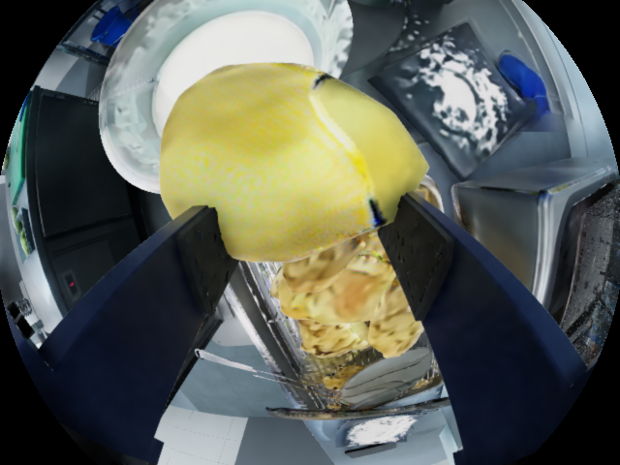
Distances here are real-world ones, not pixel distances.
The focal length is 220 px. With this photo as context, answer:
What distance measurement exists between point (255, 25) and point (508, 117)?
38.6cm

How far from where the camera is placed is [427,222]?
0.158ft

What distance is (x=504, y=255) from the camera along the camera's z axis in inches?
6.31

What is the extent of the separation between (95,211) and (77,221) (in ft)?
0.43

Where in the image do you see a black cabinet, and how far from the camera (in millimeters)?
(72, 178), 544 millimeters

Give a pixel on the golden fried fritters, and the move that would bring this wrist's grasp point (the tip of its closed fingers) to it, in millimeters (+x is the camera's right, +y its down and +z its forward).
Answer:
(329, 304), offset (16, 80, 112)

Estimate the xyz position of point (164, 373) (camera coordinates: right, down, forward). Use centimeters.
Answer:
(-3.0, 2.9, 3.1)

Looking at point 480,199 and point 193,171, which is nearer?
point 193,171

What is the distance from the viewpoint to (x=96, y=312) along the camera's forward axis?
0.02m

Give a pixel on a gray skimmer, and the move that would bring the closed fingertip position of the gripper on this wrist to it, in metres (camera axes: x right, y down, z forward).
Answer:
[383,382], offset (0.116, 0.253, 0.189)

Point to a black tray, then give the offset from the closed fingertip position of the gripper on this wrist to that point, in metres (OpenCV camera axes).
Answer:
[443, 100], offset (0.180, -0.171, 0.129)

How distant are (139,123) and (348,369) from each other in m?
0.46

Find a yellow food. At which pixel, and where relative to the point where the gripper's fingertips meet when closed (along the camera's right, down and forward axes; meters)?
(283, 152), offset (-0.010, -0.011, -0.035)

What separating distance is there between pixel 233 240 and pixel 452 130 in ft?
1.00

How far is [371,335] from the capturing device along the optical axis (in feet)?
0.62

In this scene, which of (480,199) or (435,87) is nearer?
(480,199)

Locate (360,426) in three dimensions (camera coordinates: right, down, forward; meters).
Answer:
(0.120, 0.459, 0.357)

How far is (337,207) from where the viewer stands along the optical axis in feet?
0.20

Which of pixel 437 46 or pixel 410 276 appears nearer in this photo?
pixel 410 276

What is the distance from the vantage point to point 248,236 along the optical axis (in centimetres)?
6.1

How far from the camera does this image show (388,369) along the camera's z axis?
0.27 meters

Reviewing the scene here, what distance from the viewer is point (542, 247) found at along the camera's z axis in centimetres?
10.2
